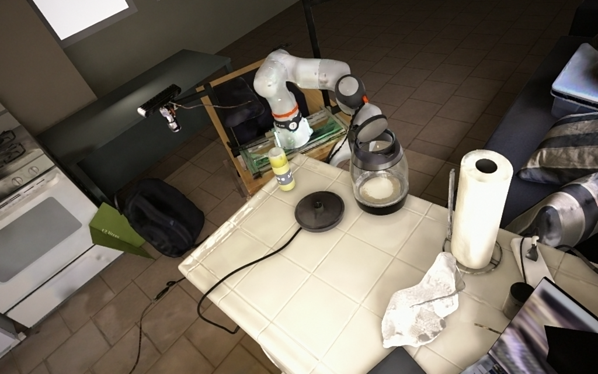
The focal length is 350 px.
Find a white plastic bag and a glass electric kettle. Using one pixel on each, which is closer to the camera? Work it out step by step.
White plastic bag: pixel (423, 319), depth ≈ 71.0 cm
Glass electric kettle: pixel (388, 193), depth ≈ 91.6 cm
Compare the depths: 71.0 < 91.6
Closer to the camera: white plastic bag
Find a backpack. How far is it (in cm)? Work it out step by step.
Pixel: (172, 221)
Edges: (141, 237), (181, 193)
Size in the image = sqrt((181 - 141)^2 + (237 - 193)^2) = 59 px
Physical size ≈ 37.3 cm
Distance from the camera = focal length * physical size / size in the image = 350 * 37.3 / 59 = 221.3 cm
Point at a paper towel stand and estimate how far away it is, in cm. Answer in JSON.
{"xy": [451, 190], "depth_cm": 77.2}
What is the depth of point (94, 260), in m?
2.30
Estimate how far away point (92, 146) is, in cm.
208.7
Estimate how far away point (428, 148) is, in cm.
247.0
